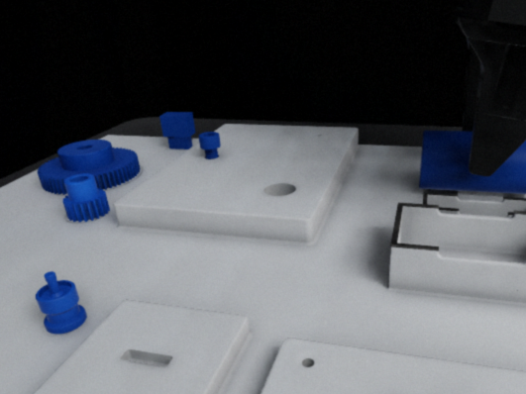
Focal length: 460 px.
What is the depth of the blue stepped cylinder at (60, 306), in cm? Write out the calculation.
True size ~ 2.3 cm
Edge pixels: (49, 271), (69, 331)
Apparent size = sqrt((69 - 49)**2 + (331 - 271)**2) = 63 px
Depth = focal length * true size / apparent size = 460 * 2.3 / 63 = 16.8 cm
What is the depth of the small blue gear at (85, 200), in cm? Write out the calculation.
True size ~ 2.6 cm
Edge pixels: (78, 174), (90, 219)
Apparent size = sqrt((90 - 78)**2 + (219 - 174)**2) = 47 px
Depth = focal length * true size / apparent size = 460 * 2.6 / 47 = 25.4 cm
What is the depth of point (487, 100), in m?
0.205
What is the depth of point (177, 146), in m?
0.355
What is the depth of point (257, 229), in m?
0.223
